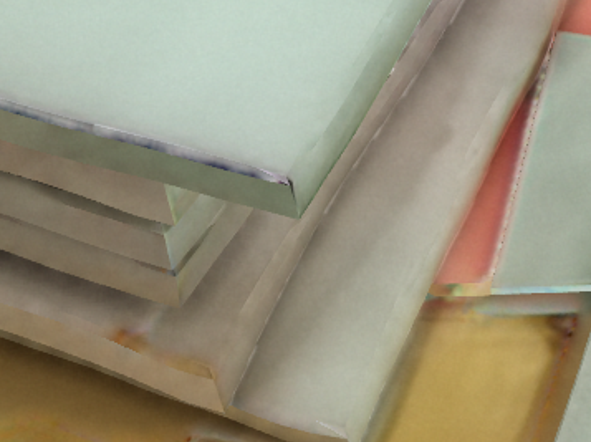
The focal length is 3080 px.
What's the depth to the spot at pixel (292, 144)? -> approximately 36.8 inches
Given 20 inches, is the spot at pixel (335, 19) nearer the camera than that? (Y/N) -> N
How far is the spot at pixel (85, 91) from me, looking through this camera? -> approximately 37.7 inches
What's the depth of the spot at pixel (91, 283) in this frame? -> approximately 43.7 inches
If I drew a straight line from the spot at pixel (292, 144) to the spot at pixel (335, 19), how long would it be? -> approximately 2.3 inches
